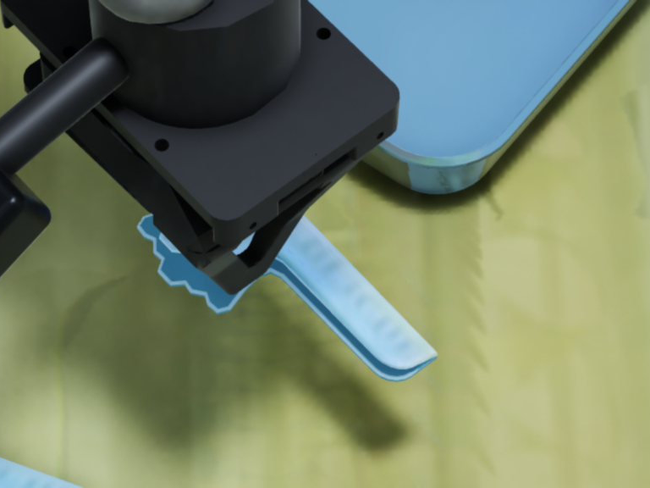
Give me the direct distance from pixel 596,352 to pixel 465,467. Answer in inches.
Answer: 2.3 inches
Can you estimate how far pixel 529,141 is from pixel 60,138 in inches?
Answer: 6.1 inches
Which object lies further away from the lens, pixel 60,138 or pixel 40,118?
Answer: Pixel 60,138
